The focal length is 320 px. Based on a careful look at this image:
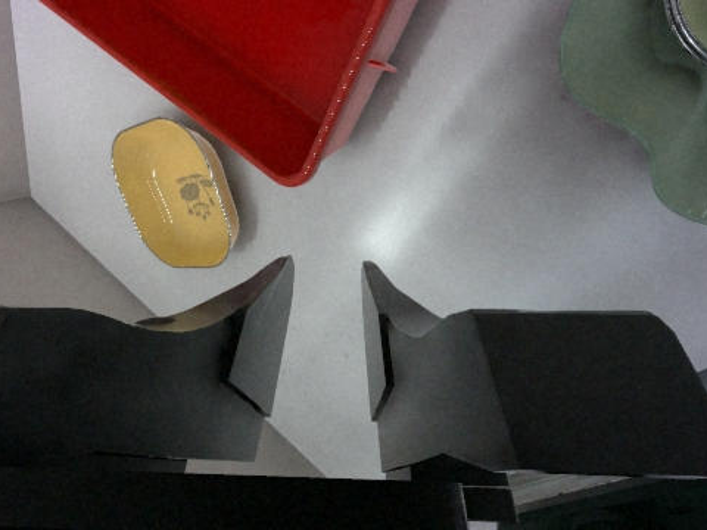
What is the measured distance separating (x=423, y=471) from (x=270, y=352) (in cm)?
6.2

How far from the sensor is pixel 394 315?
0.273 feet

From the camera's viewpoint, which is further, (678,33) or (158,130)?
(158,130)

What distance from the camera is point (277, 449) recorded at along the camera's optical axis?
445 mm

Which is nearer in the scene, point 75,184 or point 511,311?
point 511,311

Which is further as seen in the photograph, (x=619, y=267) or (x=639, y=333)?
(x=619, y=267)

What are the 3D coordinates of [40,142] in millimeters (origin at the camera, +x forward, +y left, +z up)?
(414, 429, 168)

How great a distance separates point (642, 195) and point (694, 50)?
83mm

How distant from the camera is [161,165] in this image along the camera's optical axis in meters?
0.336

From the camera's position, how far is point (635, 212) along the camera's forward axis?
196 mm

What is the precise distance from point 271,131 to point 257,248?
0.466 ft

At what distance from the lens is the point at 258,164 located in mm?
194

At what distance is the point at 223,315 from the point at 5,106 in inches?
22.02

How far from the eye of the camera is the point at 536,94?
191 mm

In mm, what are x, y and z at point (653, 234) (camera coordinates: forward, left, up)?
(197, -174, 18)

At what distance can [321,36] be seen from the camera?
0.219m

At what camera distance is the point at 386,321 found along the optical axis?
83mm
